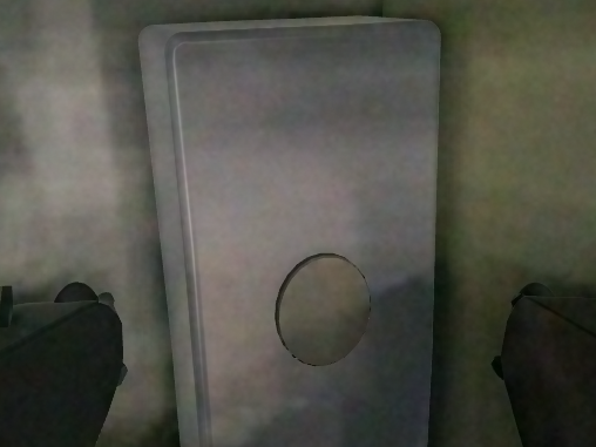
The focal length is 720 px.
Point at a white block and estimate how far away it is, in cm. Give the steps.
Location: (339, 354)
Opposite edges: (166, 294), (434, 280)
Apparent span = √((434 − 166)² + (294 − 280)²) = 268 px
Actual span ≈ 3.8 cm
Distance from the camera = focal length × actual span / apparent span = 720 × 3.8 / 268 = 10.2 cm
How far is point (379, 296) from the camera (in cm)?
10.1
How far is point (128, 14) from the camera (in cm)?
10.2
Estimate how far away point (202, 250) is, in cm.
8.9
